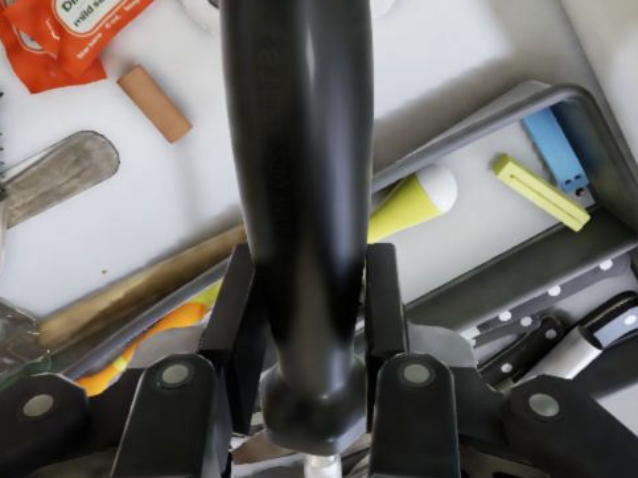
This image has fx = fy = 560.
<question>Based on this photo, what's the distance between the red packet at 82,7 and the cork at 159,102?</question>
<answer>5.6 centimetres</answer>
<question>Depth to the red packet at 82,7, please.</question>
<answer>28.4 centimetres</answer>
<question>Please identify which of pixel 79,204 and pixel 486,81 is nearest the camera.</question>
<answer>Pixel 486,81</answer>
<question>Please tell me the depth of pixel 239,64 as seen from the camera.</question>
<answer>8.7 centimetres</answer>
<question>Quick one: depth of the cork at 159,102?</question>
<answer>29.9 centimetres</answer>
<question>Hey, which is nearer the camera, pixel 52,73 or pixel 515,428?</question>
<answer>Pixel 515,428</answer>
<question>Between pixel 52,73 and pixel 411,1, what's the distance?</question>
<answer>19.2 centimetres</answer>
